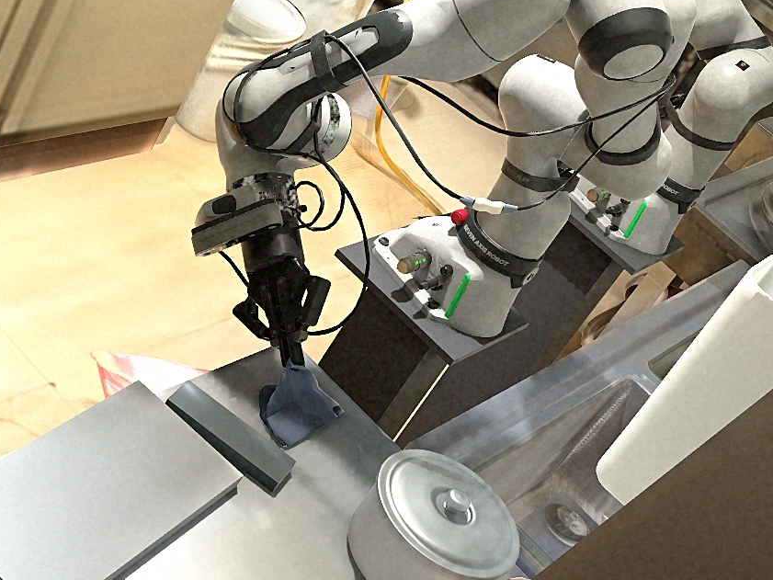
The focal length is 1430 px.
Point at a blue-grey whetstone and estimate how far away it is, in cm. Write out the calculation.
Pixel: (267, 463)
Opposite edges: (173, 392), (284, 477)
Apparent size = sqrt((284 - 173)^2 + (477 - 392)^2) = 140 px
Actual size: about 15.7 cm
Distance = focal length * actual size / apparent size = 1430 * 15.7 / 140 = 160.4 cm
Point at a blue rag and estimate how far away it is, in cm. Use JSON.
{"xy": [296, 415], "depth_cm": 169.0}
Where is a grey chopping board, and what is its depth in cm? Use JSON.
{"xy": [136, 492], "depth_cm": 146.4}
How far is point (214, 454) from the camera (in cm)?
156.3
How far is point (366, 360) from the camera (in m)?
2.125
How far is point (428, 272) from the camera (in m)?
2.052
